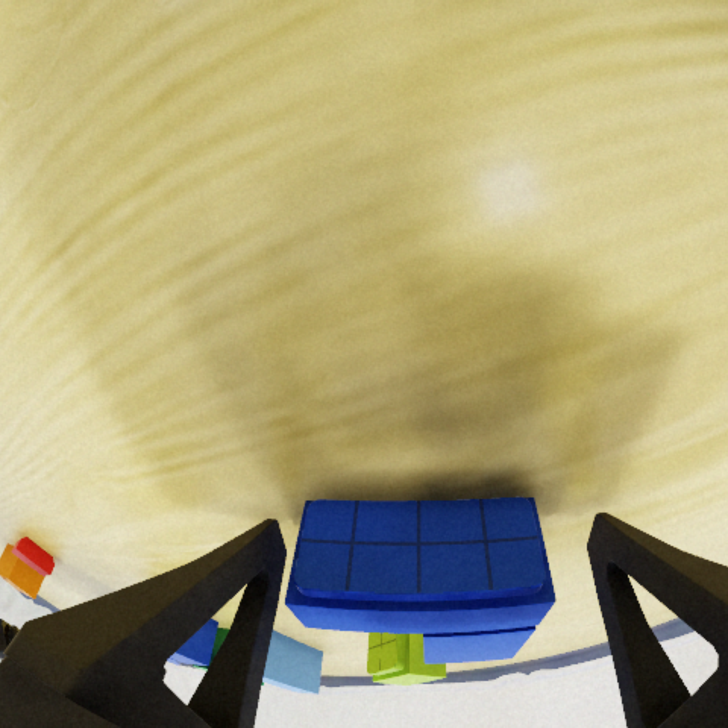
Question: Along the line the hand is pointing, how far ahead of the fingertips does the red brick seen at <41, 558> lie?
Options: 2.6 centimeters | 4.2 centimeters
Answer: 2.6 centimeters

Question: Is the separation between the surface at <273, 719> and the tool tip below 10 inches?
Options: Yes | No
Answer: No

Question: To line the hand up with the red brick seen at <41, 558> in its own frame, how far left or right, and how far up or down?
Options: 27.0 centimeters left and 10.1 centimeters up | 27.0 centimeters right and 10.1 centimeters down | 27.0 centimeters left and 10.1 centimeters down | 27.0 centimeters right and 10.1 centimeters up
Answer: 27.0 centimeters left and 10.1 centimeters down

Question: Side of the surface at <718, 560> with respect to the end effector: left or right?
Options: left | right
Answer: right

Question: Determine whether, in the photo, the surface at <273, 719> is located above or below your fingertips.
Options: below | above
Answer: below

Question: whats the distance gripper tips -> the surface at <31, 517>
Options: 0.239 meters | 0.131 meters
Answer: 0.239 meters

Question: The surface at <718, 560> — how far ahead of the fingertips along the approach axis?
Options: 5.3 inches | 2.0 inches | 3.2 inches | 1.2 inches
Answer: 1.2 inches

